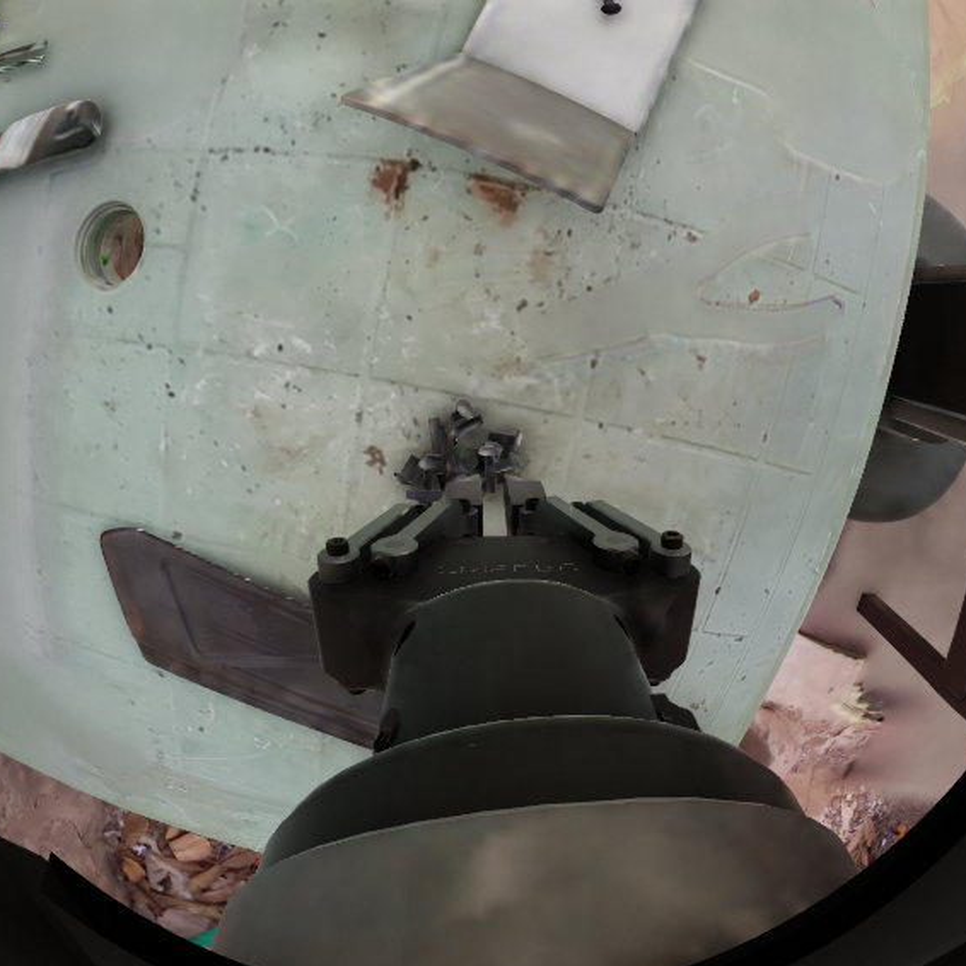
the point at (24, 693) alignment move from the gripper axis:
34.0 centimetres to the left, then 16.6 centimetres down
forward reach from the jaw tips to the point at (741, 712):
1.2 centimetres
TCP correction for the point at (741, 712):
15.8 centimetres to the right, then 15.2 centimetres down
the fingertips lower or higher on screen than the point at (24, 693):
higher
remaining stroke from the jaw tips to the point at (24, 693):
1.1 centimetres
